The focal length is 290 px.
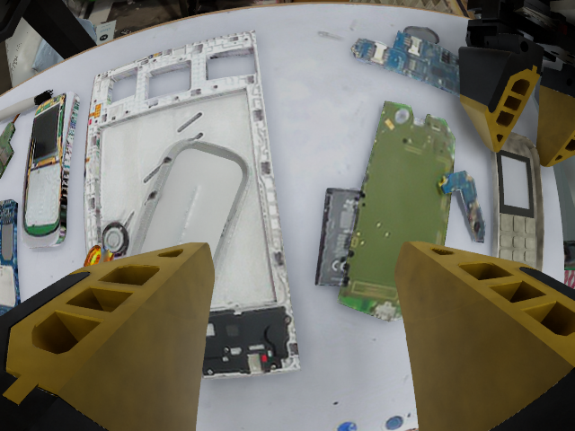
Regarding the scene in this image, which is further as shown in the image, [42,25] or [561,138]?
[42,25]

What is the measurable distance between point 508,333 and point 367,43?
0.19 metres

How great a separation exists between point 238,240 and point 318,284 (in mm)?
48

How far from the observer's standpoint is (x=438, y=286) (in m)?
0.06

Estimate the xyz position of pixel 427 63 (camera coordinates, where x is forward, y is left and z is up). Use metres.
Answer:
(0.162, -0.096, 0.105)

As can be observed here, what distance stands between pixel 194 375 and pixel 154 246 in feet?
0.34

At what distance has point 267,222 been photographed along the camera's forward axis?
147 mm

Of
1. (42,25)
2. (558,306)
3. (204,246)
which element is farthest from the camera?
(42,25)

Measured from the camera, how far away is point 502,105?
0.391 ft

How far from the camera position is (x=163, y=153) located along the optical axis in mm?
157

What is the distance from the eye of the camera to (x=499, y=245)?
147mm

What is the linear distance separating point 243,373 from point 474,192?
17.1 centimetres

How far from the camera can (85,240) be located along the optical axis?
0.482 ft

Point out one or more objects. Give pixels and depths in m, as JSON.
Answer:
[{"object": "small blue circuit board", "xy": [474, 212], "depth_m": 0.149}, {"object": "black battery", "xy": [335, 219], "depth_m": 0.149}, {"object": "opened phone component", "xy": [56, 169], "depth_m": 0.153}, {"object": "small round speaker", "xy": [112, 241], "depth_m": 0.147}, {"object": "large green circuit board", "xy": [388, 218], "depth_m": 0.147}, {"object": "grey white phone housing", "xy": [165, 173], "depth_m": 0.154}]

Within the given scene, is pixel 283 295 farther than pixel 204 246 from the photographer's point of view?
Yes

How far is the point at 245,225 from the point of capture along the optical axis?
15.1 centimetres

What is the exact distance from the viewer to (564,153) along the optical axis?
130 mm

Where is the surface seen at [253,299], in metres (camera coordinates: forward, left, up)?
(0.146, 0.018, -0.044)
